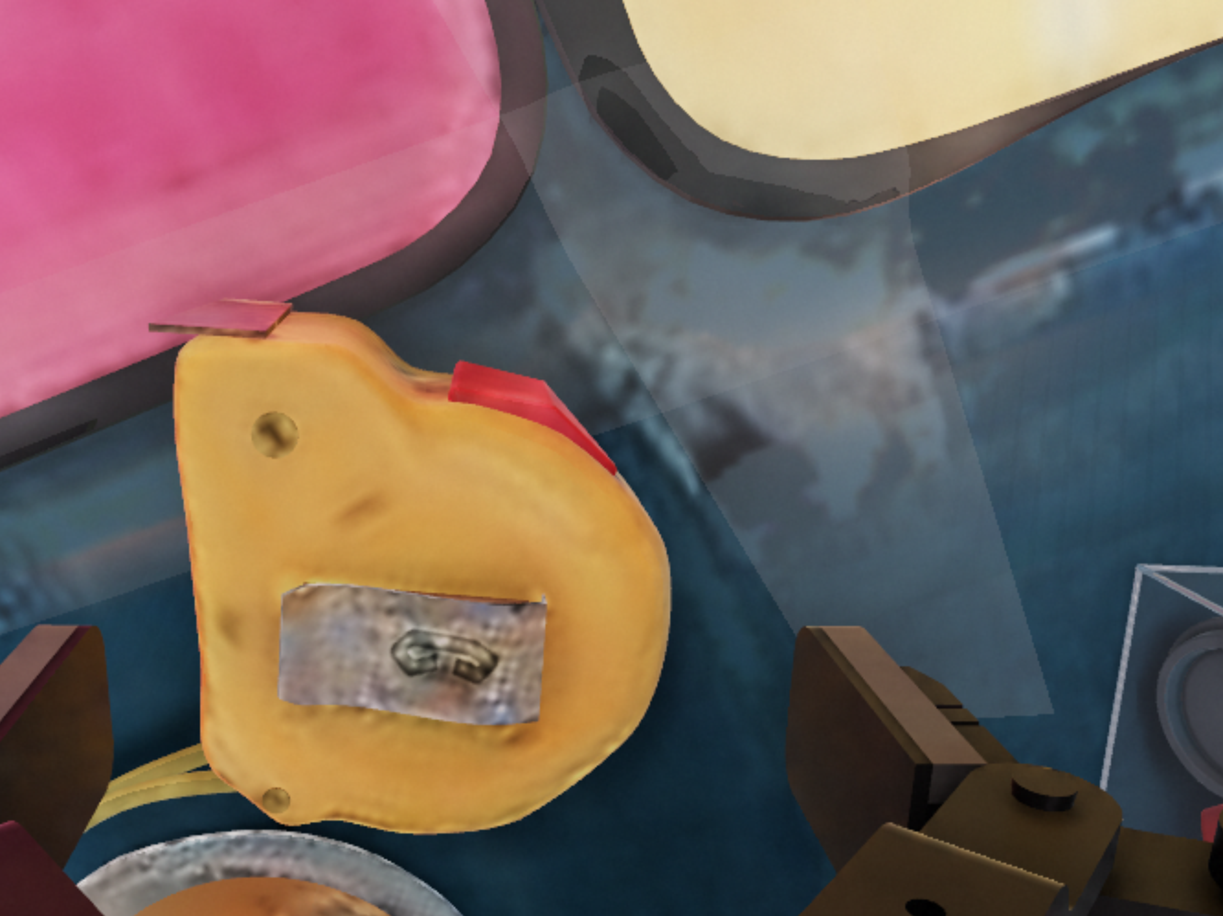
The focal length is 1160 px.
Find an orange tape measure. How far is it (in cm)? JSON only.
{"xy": [362, 492], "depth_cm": 14.9}
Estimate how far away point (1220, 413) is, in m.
0.183
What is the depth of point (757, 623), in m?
0.192
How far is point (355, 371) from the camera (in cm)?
14.4
